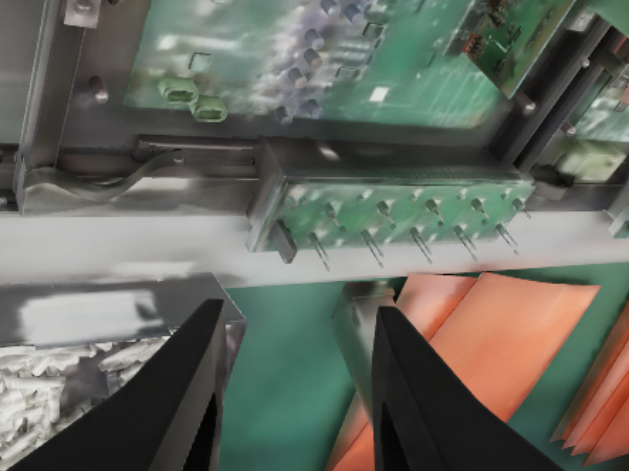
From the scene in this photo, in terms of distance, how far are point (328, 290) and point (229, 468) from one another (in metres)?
0.157

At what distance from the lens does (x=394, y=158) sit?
0.377 m

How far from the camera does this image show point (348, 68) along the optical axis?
1.089 feet

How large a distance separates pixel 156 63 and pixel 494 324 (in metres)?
0.347

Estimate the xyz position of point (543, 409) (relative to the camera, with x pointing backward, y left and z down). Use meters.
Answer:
(-0.696, -0.211, 0.161)

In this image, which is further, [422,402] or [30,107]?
[30,107]

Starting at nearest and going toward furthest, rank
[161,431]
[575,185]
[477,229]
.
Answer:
1. [161,431]
2. [477,229]
3. [575,185]

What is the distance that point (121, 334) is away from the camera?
31.7cm

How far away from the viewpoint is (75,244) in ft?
1.066

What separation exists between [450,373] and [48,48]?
0.703 feet

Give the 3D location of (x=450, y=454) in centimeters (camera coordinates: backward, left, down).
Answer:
(-7.1, -1.3, 2.1)

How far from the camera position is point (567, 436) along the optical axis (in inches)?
29.07

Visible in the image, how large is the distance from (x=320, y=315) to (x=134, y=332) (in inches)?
6.53

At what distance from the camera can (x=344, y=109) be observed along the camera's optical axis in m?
0.352

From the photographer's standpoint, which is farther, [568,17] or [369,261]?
[369,261]

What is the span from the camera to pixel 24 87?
385 mm

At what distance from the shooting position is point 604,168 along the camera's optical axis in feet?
1.543
